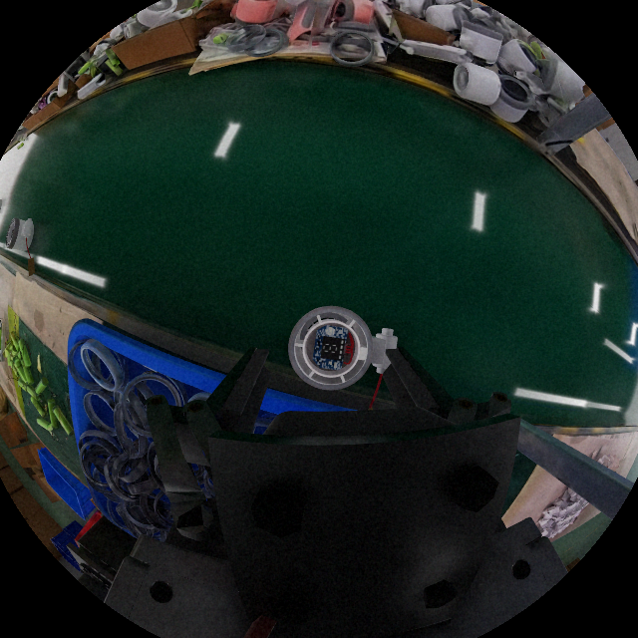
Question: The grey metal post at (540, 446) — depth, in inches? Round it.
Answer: 6 in or so.

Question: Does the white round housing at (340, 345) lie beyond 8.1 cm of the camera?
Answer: Yep

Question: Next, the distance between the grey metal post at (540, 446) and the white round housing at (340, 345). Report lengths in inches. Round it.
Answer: Somewhere around 10 in.

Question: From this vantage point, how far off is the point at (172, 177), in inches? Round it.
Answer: Roughly 8 in.

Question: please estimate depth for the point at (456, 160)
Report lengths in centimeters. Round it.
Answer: That's 21 cm.

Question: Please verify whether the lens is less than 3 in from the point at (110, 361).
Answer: Nope

